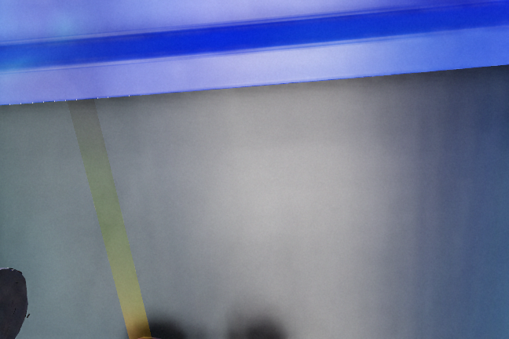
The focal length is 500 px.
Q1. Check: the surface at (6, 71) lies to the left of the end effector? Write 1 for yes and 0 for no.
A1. 1

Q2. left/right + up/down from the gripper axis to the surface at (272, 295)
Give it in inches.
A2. Left 0.3 in and down 1.3 in.

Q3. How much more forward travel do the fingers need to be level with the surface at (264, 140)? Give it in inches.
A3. Approx. 1.4 in.

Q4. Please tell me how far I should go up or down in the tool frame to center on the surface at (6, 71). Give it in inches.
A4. Up 1.5 in.

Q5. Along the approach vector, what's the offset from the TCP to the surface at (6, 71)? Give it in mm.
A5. Approx. 21 mm.

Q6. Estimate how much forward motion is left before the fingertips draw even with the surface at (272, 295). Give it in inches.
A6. Approx. 1.6 in.

